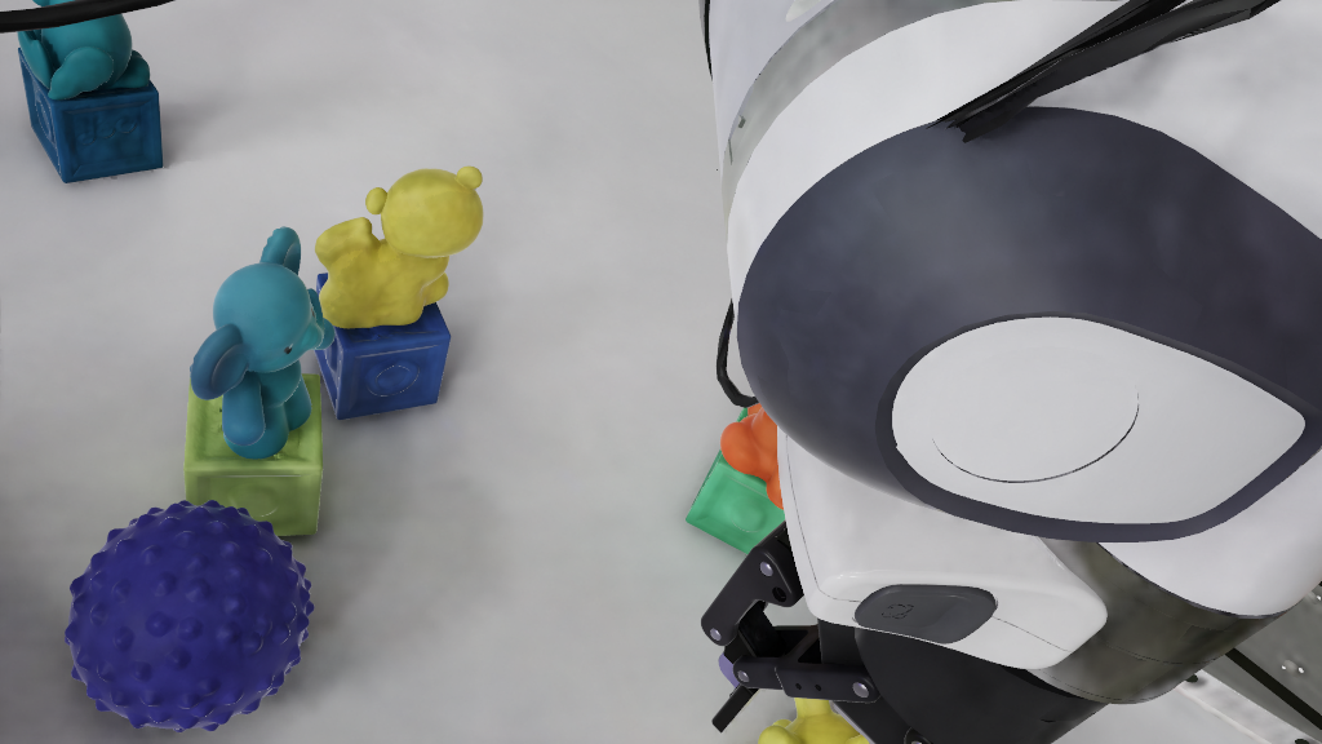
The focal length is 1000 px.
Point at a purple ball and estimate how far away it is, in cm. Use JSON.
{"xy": [187, 578], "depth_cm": 34.8}
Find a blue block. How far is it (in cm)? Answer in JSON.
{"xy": [389, 379], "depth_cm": 50.6}
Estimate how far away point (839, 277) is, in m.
0.156
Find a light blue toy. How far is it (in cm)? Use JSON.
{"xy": [267, 395], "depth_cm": 40.4}
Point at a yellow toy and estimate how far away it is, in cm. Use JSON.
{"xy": [366, 280], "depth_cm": 46.7}
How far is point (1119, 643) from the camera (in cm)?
23.7
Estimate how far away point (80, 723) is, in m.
0.383
